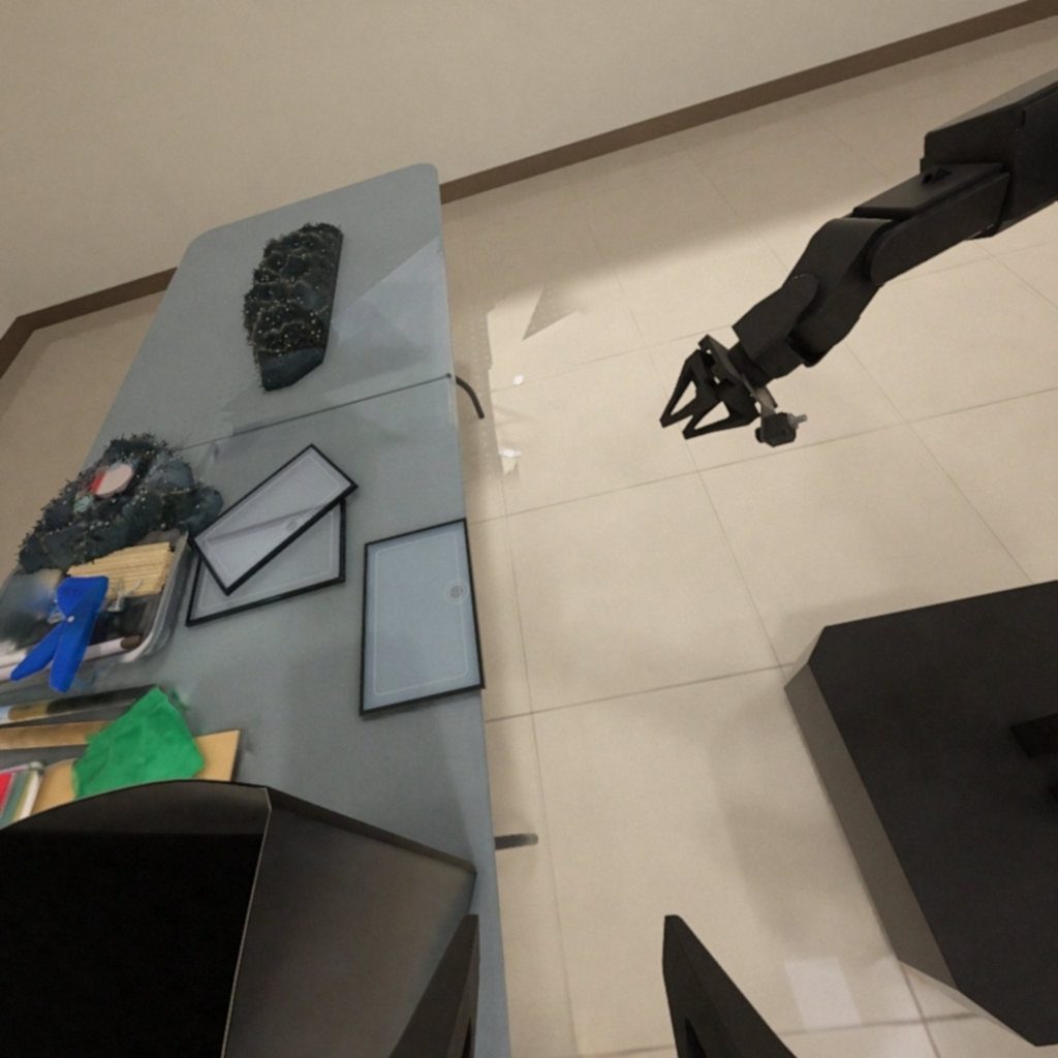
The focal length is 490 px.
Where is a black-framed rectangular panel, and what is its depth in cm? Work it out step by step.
Position in the image: (427, 647)
Endpoints: (361, 622), (478, 609)
Span in pixels = √((478 − 361)² + (622 − 609)²) = 118 px
True span ≈ 15.4 cm
Distance from the camera = focal length × true span / span in pixels = 490 × 15.4 / 118 = 63.9 cm
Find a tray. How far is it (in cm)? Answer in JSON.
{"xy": [157, 623], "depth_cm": 65.1}
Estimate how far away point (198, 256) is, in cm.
134.6
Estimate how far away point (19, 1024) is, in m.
0.215
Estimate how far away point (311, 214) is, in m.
1.337
